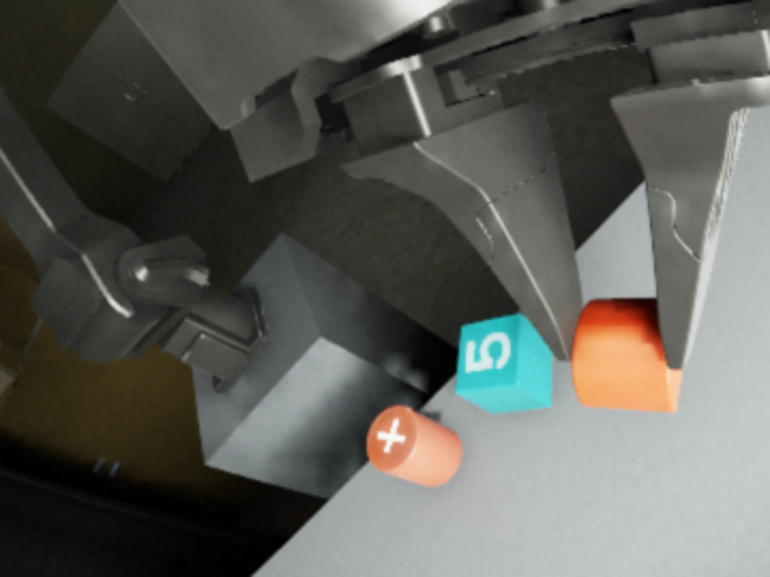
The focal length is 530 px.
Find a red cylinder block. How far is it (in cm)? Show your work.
Location: (610, 372)
Opposite edges: (626, 298), (626, 409)
Span in the image = 409 − 298 = 111 px
Physical span ≈ 3.1 cm
Depth = focal length × physical span / span in the image = 530 × 3.1 / 111 = 14.8 cm
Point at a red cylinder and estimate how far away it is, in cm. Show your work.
Location: (432, 451)
Opposite edges: (371, 427), (456, 470)
Span in the image = √((456 − 371)² + (470 − 427)²) = 95 px
Physical span ≈ 4.2 cm
Depth = focal length × physical span / span in the image = 530 × 4.2 / 95 = 23.4 cm
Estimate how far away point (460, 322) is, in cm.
96.7
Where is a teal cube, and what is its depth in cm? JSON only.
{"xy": [517, 354], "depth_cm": 20.0}
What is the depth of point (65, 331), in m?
0.28
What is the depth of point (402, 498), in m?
0.24
